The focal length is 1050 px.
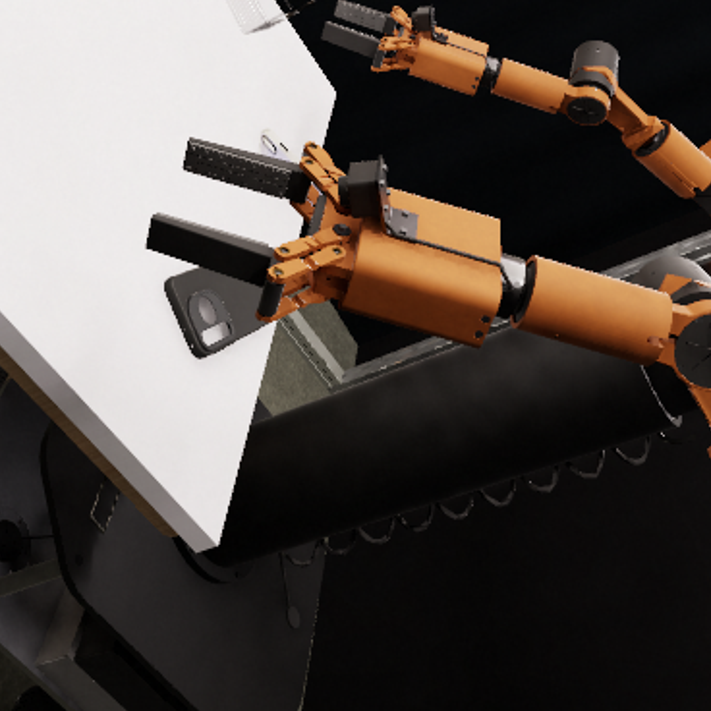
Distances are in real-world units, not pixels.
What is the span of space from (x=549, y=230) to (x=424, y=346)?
431 millimetres

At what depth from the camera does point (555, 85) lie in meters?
1.21

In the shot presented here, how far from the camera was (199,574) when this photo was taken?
1.30 metres

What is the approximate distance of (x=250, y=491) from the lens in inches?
49.03

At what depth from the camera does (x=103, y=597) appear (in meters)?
1.14

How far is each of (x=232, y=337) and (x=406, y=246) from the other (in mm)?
426

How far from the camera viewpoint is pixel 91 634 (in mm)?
1219

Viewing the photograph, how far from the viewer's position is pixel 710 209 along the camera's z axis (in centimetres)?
136.0

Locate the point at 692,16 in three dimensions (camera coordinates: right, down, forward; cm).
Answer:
(74.8, -75.0, 226.2)

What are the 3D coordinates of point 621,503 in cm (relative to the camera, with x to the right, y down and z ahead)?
(50.0, 27.2, 204.8)

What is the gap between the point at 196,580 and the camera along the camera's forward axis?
50.82 inches

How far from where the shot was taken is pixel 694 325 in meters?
0.60

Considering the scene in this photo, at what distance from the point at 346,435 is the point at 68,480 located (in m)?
0.31

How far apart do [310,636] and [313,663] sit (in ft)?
2.48

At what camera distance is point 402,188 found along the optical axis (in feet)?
8.61

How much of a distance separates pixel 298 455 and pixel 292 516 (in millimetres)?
73

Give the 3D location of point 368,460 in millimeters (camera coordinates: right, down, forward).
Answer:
(13, 113, 1181)
